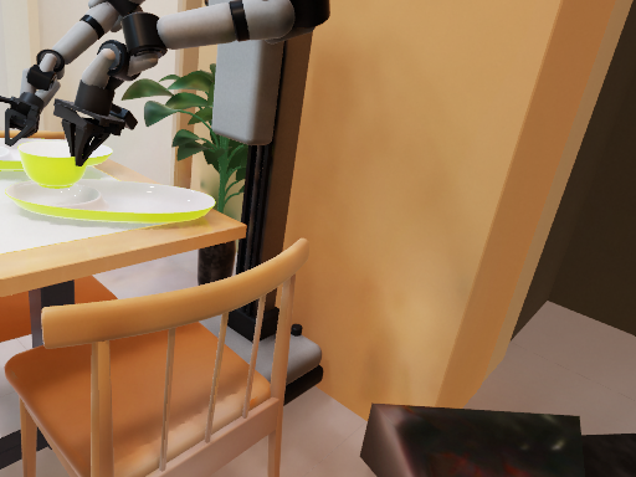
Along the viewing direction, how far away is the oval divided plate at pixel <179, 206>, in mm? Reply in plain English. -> Estimated at 984 millimetres.
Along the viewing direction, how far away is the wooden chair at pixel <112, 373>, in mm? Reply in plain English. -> Estimated at 907 millimetres.
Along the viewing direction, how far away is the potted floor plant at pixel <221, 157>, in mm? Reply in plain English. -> Estimated at 1887 millimetres.
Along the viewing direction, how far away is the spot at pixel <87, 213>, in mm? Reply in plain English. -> Estimated at 819 millimetres.
